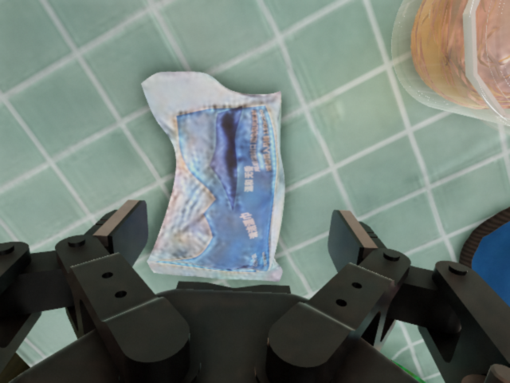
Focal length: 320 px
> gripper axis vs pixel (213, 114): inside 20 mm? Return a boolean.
False
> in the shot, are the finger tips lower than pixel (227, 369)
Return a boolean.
False.
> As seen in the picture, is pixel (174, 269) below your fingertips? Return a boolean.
True.
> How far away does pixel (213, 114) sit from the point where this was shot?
163 mm.
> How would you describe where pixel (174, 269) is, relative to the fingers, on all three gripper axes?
Left: 44 mm, down: 52 mm and forward: 36 mm.
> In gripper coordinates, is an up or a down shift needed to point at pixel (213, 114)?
Up.
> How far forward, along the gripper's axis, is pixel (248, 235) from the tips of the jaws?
14 mm.
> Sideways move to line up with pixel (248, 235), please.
Right: 4 mm.
